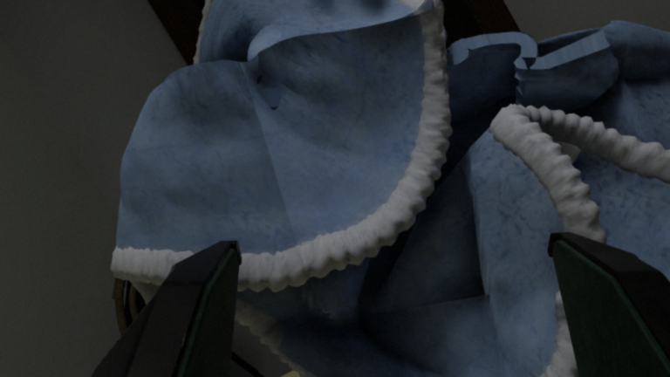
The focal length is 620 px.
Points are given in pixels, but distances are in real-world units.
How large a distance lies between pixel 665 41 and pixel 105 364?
191 mm

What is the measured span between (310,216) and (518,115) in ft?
0.203

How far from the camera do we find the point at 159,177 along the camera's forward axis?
16.7 cm

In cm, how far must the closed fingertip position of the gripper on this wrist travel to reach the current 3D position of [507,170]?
5.0

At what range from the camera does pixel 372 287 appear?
8.09 inches

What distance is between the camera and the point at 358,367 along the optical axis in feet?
0.629

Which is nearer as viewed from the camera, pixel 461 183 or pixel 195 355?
pixel 195 355

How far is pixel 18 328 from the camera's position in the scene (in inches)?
71.39

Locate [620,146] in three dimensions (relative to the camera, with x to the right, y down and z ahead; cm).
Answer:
(8.2, -1.2, 17.8)

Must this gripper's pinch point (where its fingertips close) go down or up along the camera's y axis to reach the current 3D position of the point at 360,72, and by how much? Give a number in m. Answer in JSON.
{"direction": "up", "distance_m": 0.044}

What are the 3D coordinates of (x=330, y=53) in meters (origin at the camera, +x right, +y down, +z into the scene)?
(-0.001, -0.038, 0.175)

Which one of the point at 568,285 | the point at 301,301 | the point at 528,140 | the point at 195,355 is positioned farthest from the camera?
the point at 301,301

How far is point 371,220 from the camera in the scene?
0.548 ft

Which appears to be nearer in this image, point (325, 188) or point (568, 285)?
point (568, 285)

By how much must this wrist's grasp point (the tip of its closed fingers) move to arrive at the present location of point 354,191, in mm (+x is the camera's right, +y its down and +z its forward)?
(-7, -11, 41)

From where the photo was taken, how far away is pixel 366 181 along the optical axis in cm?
17.3

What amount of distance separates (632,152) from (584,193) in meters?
0.037

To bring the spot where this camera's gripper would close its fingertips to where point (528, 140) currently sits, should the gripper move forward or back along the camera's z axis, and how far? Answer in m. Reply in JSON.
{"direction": "forward", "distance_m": 0.028}

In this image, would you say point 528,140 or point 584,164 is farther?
point 584,164

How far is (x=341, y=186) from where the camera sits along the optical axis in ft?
0.567

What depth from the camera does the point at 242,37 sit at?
19.2 cm

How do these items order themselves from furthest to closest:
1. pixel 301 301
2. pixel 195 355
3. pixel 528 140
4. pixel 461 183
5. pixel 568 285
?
pixel 301 301 > pixel 461 183 > pixel 528 140 > pixel 568 285 > pixel 195 355

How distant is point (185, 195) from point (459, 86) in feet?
0.294

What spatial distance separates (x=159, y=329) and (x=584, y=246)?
78 mm

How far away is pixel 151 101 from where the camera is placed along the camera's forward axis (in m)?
0.172

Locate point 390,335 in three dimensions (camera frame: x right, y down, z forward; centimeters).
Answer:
(1.8, 4.7, 20.0)

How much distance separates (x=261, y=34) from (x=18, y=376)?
6.107 feet
